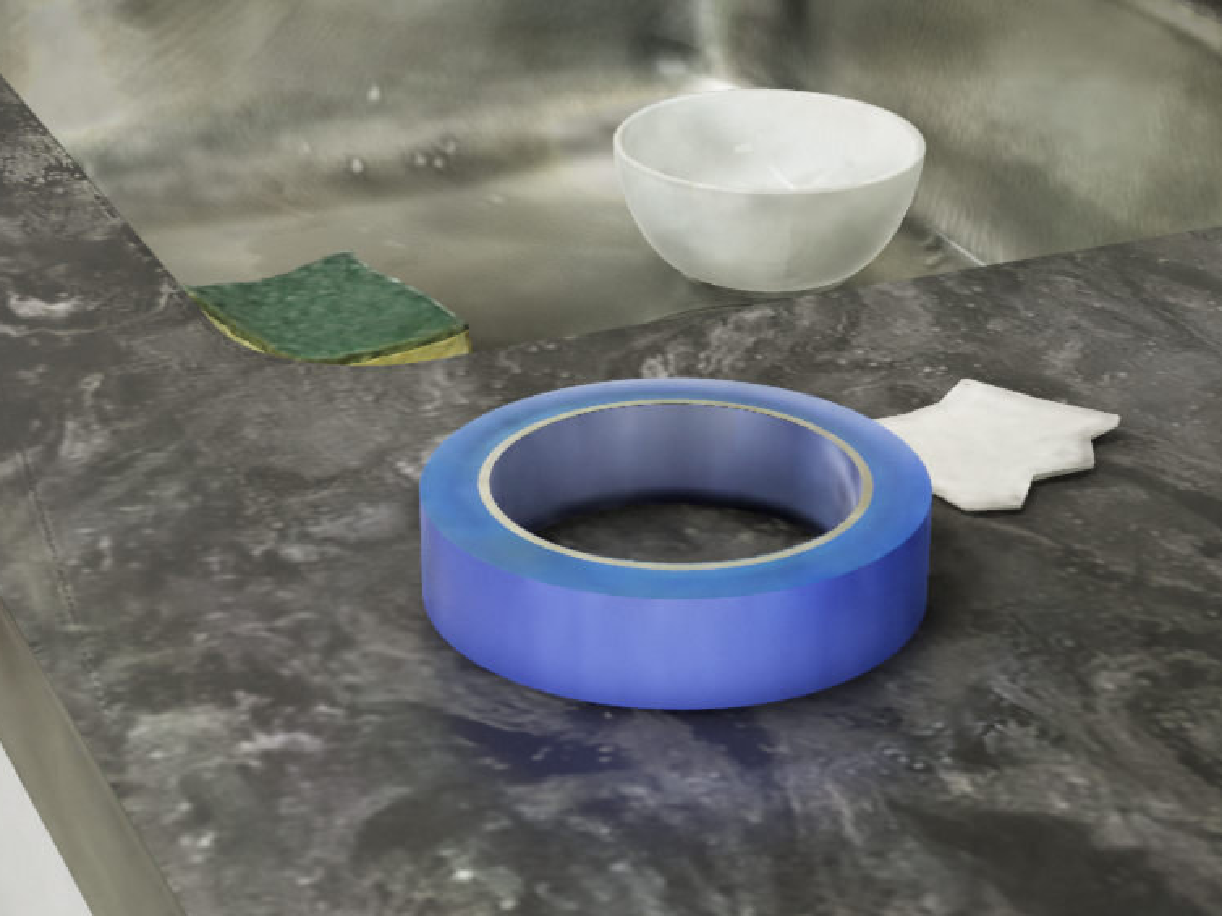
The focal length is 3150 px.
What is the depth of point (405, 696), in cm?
61.8
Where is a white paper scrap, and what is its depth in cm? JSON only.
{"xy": [1022, 442], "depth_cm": 71.9}
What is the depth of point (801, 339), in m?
0.78
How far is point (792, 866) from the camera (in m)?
0.56
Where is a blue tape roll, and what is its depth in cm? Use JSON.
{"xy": [487, 594], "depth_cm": 61.9}
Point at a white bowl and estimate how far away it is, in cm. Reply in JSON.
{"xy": [792, 186], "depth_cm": 125.2}
